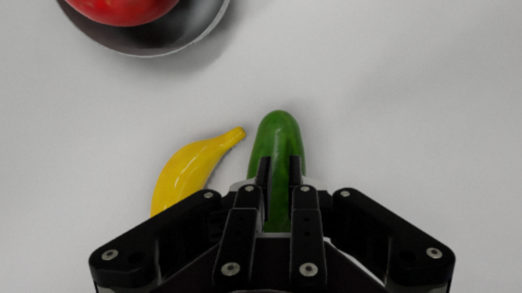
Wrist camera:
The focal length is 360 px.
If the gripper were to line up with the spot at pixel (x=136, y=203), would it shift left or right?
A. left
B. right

A

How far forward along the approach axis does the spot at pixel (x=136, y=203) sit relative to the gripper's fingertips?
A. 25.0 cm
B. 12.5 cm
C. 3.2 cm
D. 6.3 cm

D

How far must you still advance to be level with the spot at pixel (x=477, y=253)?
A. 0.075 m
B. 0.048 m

B

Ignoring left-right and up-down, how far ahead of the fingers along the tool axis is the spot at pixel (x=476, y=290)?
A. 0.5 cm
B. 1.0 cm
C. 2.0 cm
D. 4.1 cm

D

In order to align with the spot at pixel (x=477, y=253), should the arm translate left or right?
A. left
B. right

B

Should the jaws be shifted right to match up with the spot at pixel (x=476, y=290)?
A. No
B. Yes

B

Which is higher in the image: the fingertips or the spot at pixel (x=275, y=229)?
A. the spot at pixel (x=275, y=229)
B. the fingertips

B

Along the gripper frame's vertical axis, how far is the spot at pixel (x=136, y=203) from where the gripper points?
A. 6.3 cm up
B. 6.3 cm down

B

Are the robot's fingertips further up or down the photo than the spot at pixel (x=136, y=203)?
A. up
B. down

A

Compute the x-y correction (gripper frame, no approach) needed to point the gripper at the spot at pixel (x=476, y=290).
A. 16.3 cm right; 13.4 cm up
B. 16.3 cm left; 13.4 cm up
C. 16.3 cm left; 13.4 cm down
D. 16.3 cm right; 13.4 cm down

D

